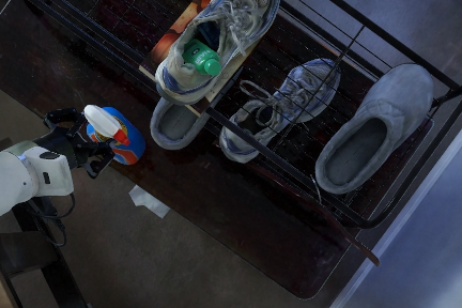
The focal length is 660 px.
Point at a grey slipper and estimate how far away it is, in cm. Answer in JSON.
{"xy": [414, 89], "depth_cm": 108.4}
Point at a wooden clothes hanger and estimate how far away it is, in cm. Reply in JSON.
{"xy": [294, 194], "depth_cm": 121.0}
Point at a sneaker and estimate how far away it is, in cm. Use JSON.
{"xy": [236, 25], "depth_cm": 101.6}
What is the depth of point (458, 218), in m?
1.74
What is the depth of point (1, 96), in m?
2.22
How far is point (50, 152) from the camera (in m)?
1.05
